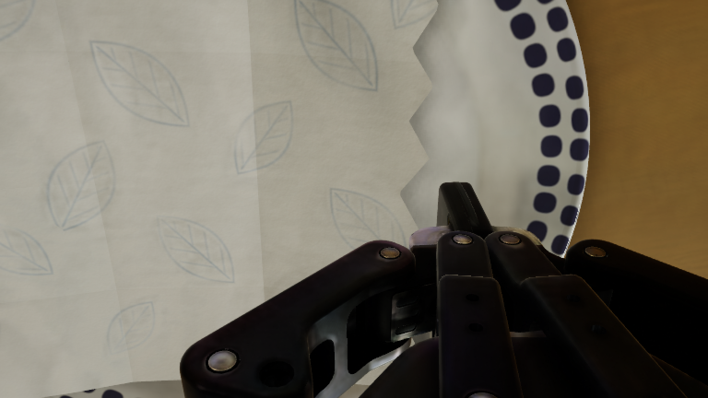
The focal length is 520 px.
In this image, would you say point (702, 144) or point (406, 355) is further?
point (702, 144)

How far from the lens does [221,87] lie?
0.18m

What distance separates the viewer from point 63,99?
0.583ft

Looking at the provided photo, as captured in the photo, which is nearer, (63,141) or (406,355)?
(406,355)

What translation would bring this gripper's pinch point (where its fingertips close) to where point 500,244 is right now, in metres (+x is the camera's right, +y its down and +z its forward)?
(0.002, 0.008, -0.049)

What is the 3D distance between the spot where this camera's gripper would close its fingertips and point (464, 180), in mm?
31

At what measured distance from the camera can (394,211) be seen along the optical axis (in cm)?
19.5

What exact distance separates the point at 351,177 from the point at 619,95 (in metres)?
0.10

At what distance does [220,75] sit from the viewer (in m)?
0.18

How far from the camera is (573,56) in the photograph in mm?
167

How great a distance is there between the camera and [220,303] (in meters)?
0.22

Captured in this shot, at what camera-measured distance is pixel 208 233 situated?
206 millimetres

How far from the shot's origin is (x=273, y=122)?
0.615 ft

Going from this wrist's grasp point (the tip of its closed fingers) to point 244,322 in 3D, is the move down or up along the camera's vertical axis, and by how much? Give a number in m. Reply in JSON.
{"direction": "down", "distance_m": 0.020}

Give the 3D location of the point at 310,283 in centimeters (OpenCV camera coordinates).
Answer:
(-0.9, 1.8, 11.0)

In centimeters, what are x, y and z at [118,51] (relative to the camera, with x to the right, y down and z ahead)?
(-7.9, -5.0, 17.4)

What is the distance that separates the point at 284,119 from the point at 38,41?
8.3 centimetres

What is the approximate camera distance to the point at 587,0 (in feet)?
0.58

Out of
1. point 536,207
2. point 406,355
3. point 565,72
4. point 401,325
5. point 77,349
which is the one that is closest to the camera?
point 406,355

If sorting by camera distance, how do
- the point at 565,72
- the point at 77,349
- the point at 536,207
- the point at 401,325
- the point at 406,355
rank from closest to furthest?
the point at 406,355 → the point at 401,325 → the point at 565,72 → the point at 536,207 → the point at 77,349

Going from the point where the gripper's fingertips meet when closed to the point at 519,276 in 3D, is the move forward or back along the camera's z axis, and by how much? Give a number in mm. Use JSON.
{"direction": "back", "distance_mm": 61}

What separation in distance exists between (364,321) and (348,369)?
0.057 ft

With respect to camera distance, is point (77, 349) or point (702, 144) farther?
point (77, 349)

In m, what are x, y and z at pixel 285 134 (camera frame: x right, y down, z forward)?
(-0.025, -0.023, 0.189)

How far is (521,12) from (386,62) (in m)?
0.04

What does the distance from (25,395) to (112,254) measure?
77 mm
